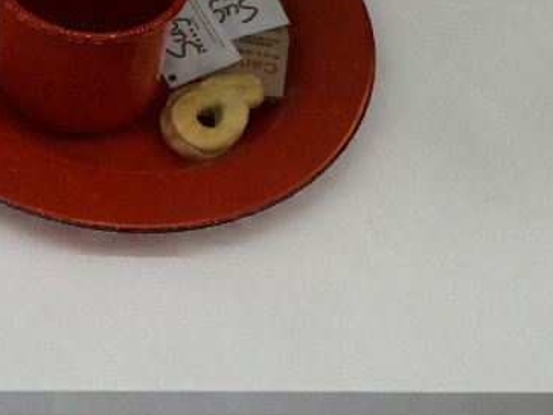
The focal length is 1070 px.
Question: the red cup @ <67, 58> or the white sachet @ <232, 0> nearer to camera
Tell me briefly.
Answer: The red cup is in front.

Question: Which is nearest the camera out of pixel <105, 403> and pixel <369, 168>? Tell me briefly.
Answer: Pixel <105, 403>, I think.

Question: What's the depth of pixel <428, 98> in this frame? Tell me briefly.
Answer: 570 millimeters.

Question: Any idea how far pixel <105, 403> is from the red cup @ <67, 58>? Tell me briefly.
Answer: The distance is about 147 millimeters.

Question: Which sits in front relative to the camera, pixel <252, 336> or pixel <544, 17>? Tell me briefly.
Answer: Pixel <252, 336> is closer to the camera.

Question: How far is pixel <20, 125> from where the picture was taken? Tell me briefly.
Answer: 501 millimeters.

